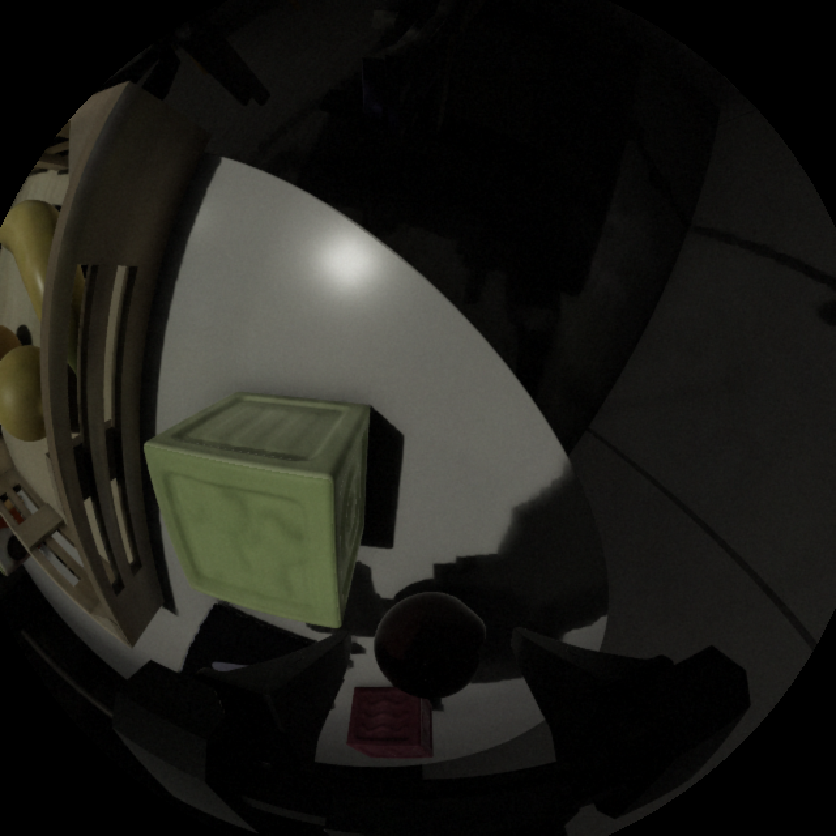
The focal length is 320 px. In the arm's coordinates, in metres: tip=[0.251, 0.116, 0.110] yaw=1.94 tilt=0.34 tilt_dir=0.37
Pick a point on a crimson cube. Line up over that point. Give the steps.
Crimson cube: pixel (379, 725)
Going straight down, the gripper lands at: (431, 606)
Error right in the image ≈ -0.034 m
Error up in the image ≈ -0.115 m
Image right, in the arm's axes = (cos(yaw), sin(yaw)) = (cos(1.94), sin(1.94)) = (-0.361, 0.933)
Image up, in the arm's axes = (-sin(yaw), cos(yaw)) = (-0.933, -0.361)
Move = error right × image right + error up × image up = -0.034 × (-0.361, 0.933) + (-0.115) × (-0.933, -0.361) = (0.120, 0.010) m
Target = tip + move = (0.251, 0.116) + (0.120, 0.010) = (0.371, 0.126) m
Length of the move = √(0.120² + 0.010²) = 0.120 m
Lined up to begin with (within 0.02 m)? 0.120 ≥ 0.02, so no
